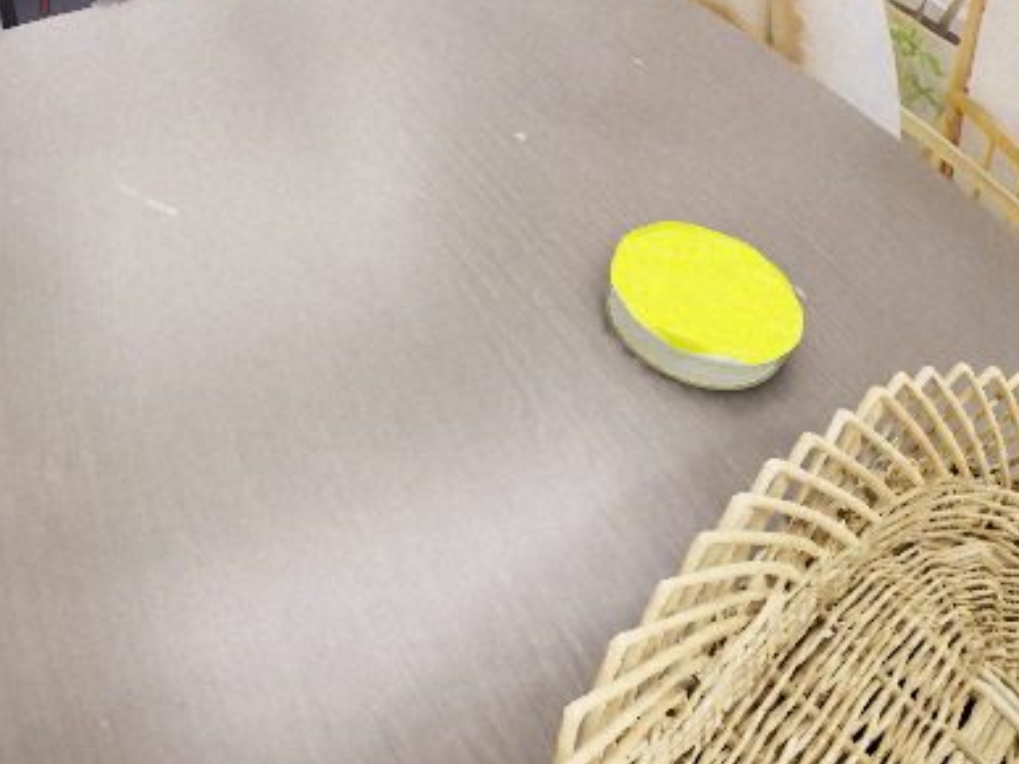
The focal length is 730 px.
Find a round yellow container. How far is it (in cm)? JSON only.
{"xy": [693, 304], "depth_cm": 30.4}
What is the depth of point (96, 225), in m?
0.276
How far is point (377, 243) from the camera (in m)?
0.310
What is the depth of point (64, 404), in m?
0.217
